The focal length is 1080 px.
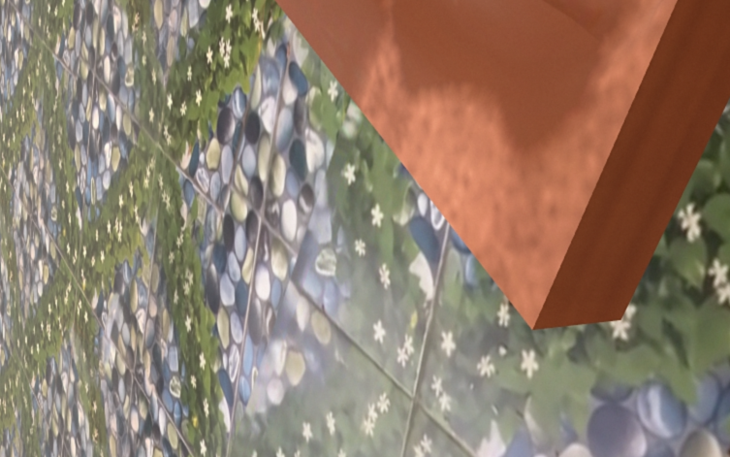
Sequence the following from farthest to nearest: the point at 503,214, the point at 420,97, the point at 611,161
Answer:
1. the point at 420,97
2. the point at 503,214
3. the point at 611,161

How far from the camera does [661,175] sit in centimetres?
17.0

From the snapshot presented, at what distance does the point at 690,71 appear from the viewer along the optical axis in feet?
0.520

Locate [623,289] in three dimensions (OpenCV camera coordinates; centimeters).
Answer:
(4.4, 1.0, 18.3)

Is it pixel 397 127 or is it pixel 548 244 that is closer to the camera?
pixel 548 244

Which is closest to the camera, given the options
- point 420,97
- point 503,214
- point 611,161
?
point 611,161

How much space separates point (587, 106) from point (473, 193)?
3.2cm

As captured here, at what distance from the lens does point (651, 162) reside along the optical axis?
167 mm

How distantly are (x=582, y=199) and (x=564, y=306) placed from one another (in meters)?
0.021

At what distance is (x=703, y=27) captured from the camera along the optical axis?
0.506ft

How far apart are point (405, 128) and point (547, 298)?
5.0 cm

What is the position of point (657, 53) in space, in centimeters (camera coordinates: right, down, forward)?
(4.2, -2.5, 15.3)

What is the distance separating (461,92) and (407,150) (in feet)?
0.067

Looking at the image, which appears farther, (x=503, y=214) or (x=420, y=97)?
(x=420, y=97)

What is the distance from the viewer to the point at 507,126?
0.181 metres

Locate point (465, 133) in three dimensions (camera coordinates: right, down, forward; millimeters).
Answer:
(18, -17, 192)

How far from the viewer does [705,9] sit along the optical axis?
152 millimetres

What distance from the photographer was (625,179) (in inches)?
6.54

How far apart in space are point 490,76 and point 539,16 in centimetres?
1.5

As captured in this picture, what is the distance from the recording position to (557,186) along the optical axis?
0.562ft

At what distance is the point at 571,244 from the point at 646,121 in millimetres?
22

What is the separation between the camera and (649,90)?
157 millimetres
